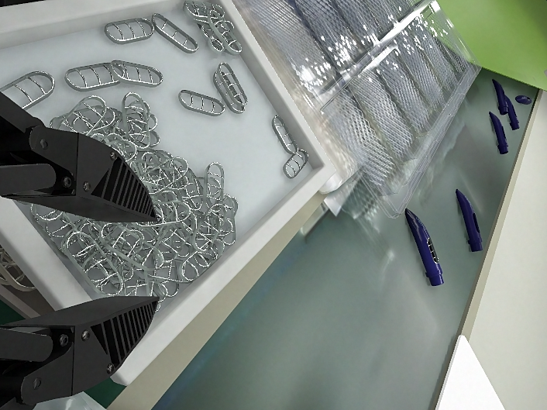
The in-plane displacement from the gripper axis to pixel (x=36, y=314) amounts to 11.3 cm left and 4.1 cm down.
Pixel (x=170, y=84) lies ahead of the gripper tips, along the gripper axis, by 17.1 cm.
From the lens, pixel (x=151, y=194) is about 30.6 cm away.
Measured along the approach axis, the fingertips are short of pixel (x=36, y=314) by 6.7 cm.
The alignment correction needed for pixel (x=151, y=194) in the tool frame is 5.0 cm left and 5.4 cm up.
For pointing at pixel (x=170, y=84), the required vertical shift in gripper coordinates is up.
